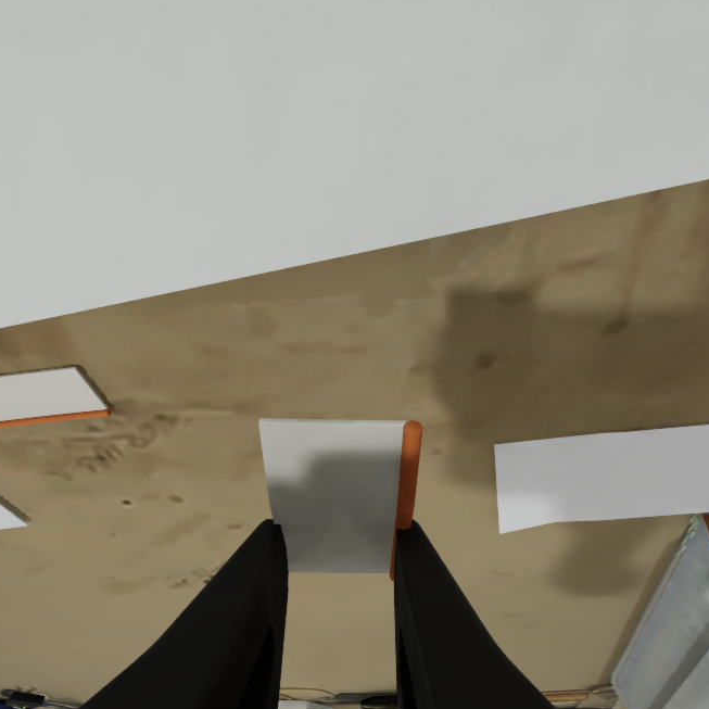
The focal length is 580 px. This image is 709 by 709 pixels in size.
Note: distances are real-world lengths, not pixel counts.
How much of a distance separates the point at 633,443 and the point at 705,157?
0.414 feet

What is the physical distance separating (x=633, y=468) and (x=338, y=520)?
0.143 meters

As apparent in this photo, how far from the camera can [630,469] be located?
19.1cm

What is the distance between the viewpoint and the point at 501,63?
0.222ft

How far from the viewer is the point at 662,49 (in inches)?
2.60

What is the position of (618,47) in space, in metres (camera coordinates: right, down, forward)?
(0.030, -0.035, 0.066)

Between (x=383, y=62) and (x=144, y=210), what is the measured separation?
0.039 metres

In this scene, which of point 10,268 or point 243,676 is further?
point 10,268

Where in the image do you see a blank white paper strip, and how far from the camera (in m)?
(558, 481), 0.197 m

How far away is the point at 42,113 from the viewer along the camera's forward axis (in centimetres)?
7.3

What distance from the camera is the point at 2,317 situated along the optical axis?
0.324ft

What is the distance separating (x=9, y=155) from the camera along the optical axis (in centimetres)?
7.8

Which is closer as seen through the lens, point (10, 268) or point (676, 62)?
point (676, 62)

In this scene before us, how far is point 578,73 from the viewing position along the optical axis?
0.068 metres

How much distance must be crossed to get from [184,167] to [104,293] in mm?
28

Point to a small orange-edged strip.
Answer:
[30,391]

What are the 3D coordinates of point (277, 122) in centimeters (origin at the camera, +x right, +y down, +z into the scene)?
(-1.0, -2.9, 7.3)

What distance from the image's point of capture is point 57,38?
0.067 m
